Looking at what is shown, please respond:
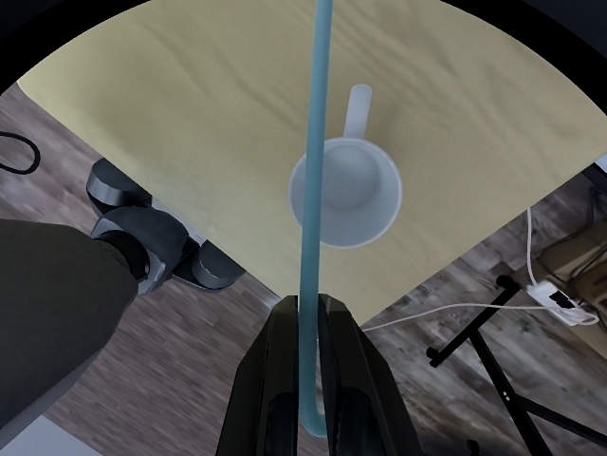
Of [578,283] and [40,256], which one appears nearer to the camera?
[40,256]

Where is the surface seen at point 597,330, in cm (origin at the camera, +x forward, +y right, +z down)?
(91.0, 114.1, 39.5)

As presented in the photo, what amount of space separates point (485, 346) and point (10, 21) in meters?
1.29

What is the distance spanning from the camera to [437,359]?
1149mm

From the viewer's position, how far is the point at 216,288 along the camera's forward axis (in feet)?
1.42

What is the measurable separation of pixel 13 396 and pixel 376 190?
13.48 inches

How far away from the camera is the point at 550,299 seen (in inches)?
34.76

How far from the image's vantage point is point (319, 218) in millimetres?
93

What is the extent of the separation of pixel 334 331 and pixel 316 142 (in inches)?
2.75

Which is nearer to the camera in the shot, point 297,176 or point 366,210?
point 297,176

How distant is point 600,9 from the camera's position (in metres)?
0.01

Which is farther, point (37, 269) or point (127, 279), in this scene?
point (127, 279)

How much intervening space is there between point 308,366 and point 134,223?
1.297ft

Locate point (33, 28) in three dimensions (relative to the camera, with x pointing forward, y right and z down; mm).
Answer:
(11, -13, -9)

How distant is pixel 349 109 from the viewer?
190 millimetres

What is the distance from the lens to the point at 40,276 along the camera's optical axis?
215 millimetres

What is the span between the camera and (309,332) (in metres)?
0.09
